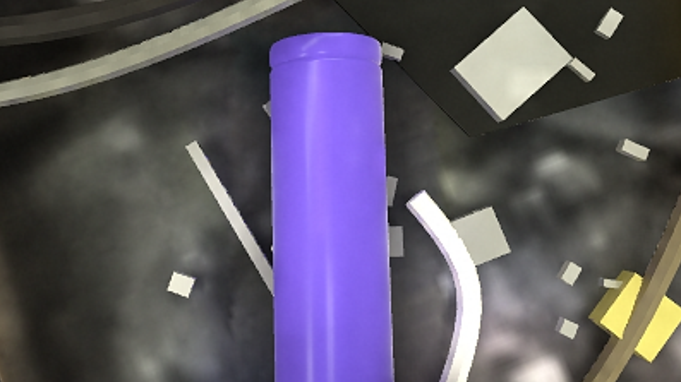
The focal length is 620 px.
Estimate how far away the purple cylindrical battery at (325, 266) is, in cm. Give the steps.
Actual size ≈ 1.7 cm
Edges: (272, 268), (389, 265)
Size in the image = √((389 - 272)² + (268 - 265)²) = 117 px
Distance = focal length × actual size / size in the image = 620 × 1.7 / 117 = 9.0 cm
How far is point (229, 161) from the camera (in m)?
0.108
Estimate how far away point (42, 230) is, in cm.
10.7
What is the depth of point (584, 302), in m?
0.104
